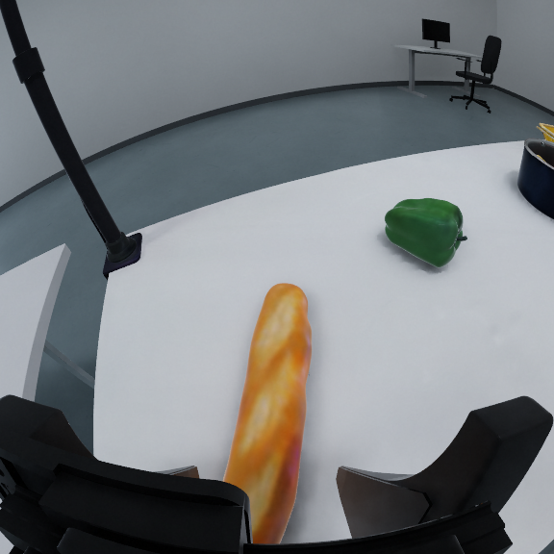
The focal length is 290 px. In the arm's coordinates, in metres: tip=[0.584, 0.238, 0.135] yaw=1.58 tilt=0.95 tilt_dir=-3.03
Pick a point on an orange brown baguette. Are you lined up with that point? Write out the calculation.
Orange brown baguette: pixel (257, 440)
Going straight down, the gripper lands at: (280, 480)
Gap right in the image: about -0.016 m
Gap up in the image: about 0.030 m
Image right, in the arm's axes = (cos(yaw), sin(yaw)) = (cos(1.58), sin(1.58)) = (-0.009, 1.000)
Image up, in the arm's axes = (-sin(yaw), cos(yaw)) = (-1.000, -0.009)
Move = gap right * image right + gap up * image up = -0.016 * (-0.009, 1.000) + 0.030 * (-1.000, -0.009) = (-0.030, -0.016) m
New position = tip + move = (0.584, 0.238) + (-0.030, -0.016) = (0.554, 0.222) m
Length of the move = sqrt((-0.030)^2 + (-0.016)^2) = 0.034 m
Lined up (within 0.02 m)? 0.034 >= 0.02, so no
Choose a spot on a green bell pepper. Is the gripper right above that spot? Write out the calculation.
Green bell pepper: pixel (436, 223)
Going straight down, the gripper lands at: (280, 480)
Gap right in the image: about 0.175 m
Gap up in the image: about 0.212 m
Image right, in the arm's axes = (cos(yaw), sin(yaw)) = (cos(1.58), sin(1.58)) = (-0.009, 1.000)
Image up, in the arm's axes = (-sin(yaw), cos(yaw)) = (-1.000, -0.009)
Move = gap right * image right + gap up * image up = 0.175 * (-0.009, 1.000) + 0.212 * (-1.000, -0.009) = (-0.214, 0.173) m
New position = tip + move = (0.584, 0.238) + (-0.214, 0.173) = (0.370, 0.411) m
Length of the move = sqrt((-0.214)^2 + 0.173^2) = 0.275 m
Lined up (within 0.02 m)? 0.275 >= 0.02, so no
